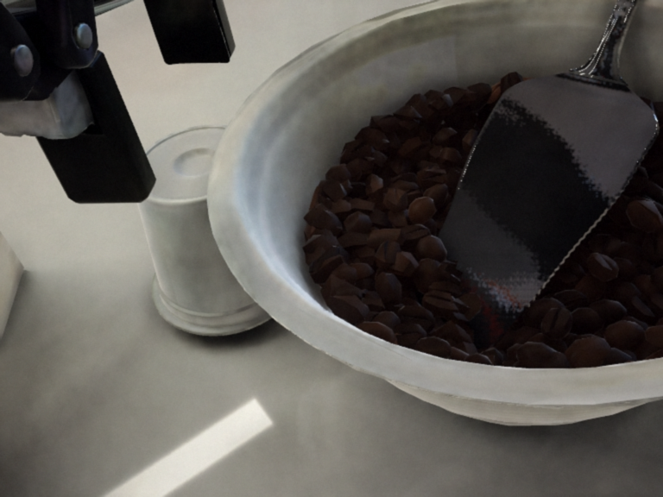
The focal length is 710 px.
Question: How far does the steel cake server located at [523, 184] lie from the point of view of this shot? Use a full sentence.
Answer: The depth of the steel cake server located at [523, 184] is 20.2 cm.

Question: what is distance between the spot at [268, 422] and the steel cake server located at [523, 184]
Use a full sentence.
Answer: Between the spot at [268, 422] and the steel cake server located at [523, 184], the distance is 9.7 cm.

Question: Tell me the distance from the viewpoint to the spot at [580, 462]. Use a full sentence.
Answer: Relative to the camera, the spot at [580, 462] sits at a depth of 17.2 cm.

